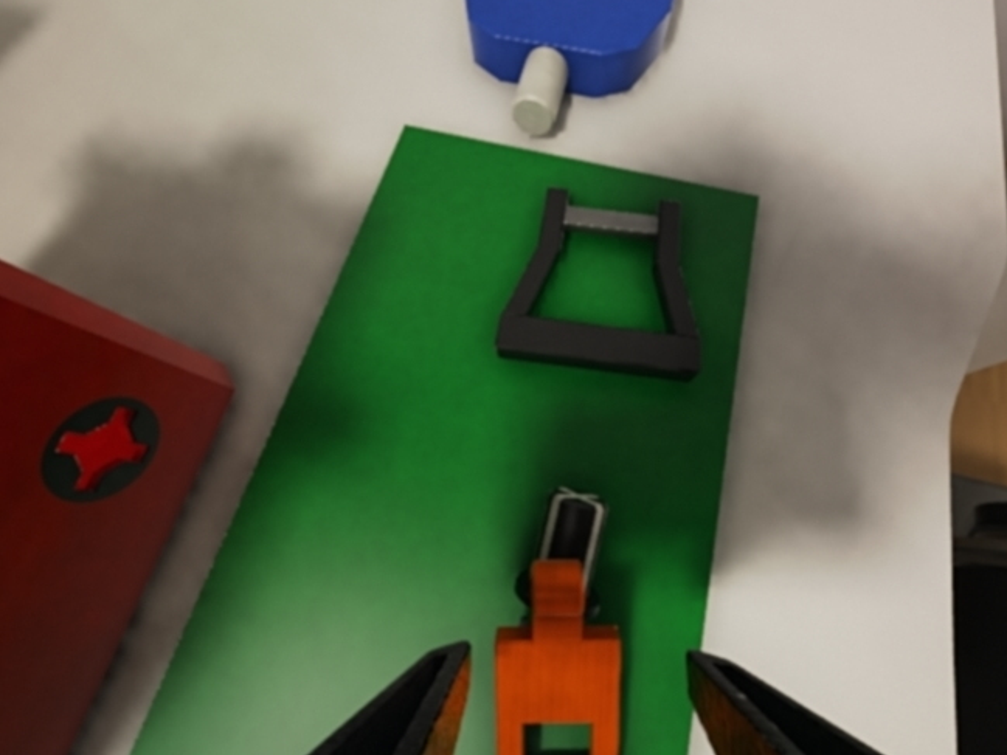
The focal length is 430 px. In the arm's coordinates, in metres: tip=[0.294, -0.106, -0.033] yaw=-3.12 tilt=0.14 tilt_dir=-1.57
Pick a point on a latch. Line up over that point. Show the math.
Latch: at (557, 681)
Going straight down, the gripper lands at: (576, 657)
Offset right in the picture ≈ -0.004 m
Offset up in the picture ≈ -0.006 m
Picture right, in the arm's axes = (cos(yaw), sin(yaw)) = (cos(-3.12), sin(-3.12)) = (-1.000, -0.022)
Picture up, in the arm's axes = (-sin(yaw), cos(yaw)) = (0.022, -1.000)
Move = offset right × picture right + offset up × picture up = -0.004 × (-1.000, -0.022) + (-0.006) × (0.022, -1.000) = (0.004, 0.006) m
Goal = tip + move = (0.294, -0.106) + (0.004, 0.006) = (0.298, -0.100) m
Length of the move = √(0.004² + 0.006²) = 0.007 m
Lined up to begin with (within 0.02 m)? 0.007 < 0.02, so yes
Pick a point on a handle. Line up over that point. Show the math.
Handle: at (677, 360)
Going straight down, the gripper lands at: (576, 657)
Offset right in the picture ≈ 0.036 m
Offset up in the picture ≈ 0.080 m
Picture right, in the arm's axes = (cos(yaw), sin(yaw)) = (cos(-3.12), sin(-3.12)) = (-1.000, -0.022)
Picture up, in the arm's axes = (-sin(yaw), cos(yaw)) = (0.022, -1.000)
Move = offset right × picture right + offset up × picture up = 0.036 × (-1.000, -0.022) + 0.080 × (0.022, -1.000) = (-0.034, -0.081) m
Goal = tip + move = (0.294, -0.106) + (-0.034, -0.081) = (0.260, -0.187) m
Length of the move = √((-0.034)² + (-0.081)²) = 0.088 m
Lined up to begin with (within 0.02 m)? 0.088 ≥ 0.02, so no
